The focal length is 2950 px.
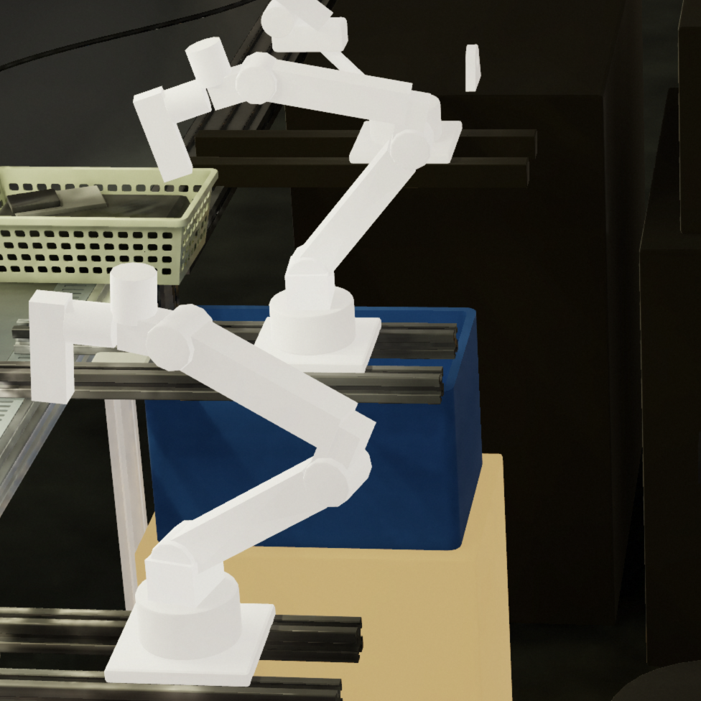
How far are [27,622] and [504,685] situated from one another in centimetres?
103.5

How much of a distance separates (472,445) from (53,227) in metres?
0.531

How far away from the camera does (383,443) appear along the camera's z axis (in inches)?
124.97

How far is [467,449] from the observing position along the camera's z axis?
3.266 m

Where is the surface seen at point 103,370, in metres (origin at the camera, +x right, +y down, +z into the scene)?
(-0.256, 0.020, 3.058)

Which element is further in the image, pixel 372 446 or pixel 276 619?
pixel 372 446

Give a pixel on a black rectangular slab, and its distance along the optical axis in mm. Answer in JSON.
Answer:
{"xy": [26, 199], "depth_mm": 3397}

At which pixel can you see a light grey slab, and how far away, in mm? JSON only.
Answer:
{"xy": [88, 202], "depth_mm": 3398}

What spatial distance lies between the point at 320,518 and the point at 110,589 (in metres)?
1.142

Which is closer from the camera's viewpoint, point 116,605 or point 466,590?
point 466,590

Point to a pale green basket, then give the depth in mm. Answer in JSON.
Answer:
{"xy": [209, 178], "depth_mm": 3406}

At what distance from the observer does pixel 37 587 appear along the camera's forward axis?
14.188ft

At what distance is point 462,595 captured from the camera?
3211 mm

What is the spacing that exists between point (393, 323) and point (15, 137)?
90.3cm

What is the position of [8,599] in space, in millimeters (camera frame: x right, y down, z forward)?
(-497, 362, 4297)

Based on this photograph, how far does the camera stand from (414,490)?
319.2cm

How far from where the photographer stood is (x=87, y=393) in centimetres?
306.3

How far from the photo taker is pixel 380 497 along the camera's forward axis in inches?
126.04

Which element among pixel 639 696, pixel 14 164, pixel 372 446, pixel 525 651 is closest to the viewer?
pixel 639 696

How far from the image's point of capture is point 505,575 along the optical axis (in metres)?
3.481
